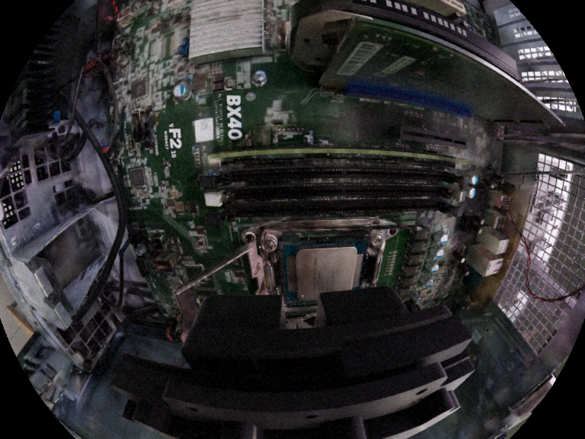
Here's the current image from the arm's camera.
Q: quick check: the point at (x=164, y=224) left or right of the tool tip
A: left
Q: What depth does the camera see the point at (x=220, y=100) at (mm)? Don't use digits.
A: one hundred millimetres
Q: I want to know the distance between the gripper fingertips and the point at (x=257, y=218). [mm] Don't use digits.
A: eighty-four millimetres
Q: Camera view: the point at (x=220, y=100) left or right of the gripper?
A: left
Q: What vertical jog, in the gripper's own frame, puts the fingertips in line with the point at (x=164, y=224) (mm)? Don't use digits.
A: up by seventy-seven millimetres
